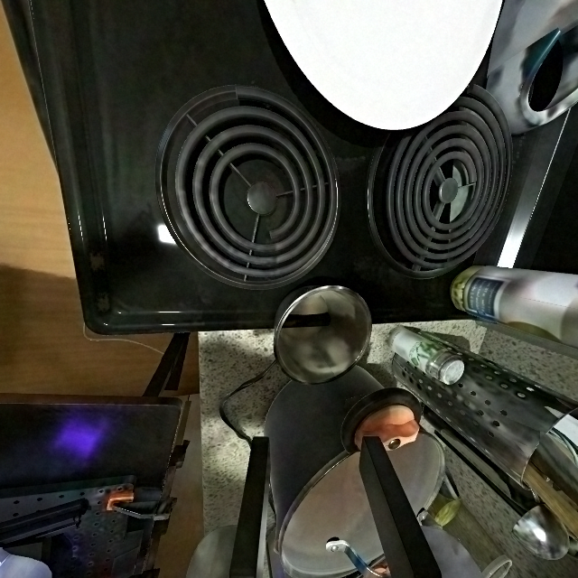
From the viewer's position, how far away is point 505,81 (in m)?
0.21

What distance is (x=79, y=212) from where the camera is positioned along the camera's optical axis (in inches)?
5.87

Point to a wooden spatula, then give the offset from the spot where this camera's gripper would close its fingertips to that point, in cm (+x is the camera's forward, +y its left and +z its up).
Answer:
(562, 467), offset (8.7, -24.0, -9.0)

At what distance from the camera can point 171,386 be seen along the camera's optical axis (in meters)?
1.06

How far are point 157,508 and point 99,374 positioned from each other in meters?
1.04

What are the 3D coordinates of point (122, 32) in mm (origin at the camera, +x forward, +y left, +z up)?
(137, 120, 185)

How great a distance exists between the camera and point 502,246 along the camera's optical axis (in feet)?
0.98

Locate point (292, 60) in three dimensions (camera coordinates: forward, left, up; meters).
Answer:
(0.169, -0.003, 0.204)

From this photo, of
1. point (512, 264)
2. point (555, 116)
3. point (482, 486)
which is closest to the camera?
point (555, 116)

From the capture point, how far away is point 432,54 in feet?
0.61

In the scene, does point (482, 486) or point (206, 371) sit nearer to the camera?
point (206, 371)

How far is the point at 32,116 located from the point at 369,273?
53.69 inches

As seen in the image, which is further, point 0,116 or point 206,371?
point 0,116

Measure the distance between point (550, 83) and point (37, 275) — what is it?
1.59m

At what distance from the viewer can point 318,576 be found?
23.2cm

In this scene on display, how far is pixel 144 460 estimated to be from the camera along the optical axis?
1.124 ft

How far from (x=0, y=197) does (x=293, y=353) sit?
1.36 metres

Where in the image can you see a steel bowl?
(309, 346)

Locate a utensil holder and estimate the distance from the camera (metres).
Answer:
(510,456), 0.215 metres

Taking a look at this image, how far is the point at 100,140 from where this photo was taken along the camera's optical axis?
0.15 m
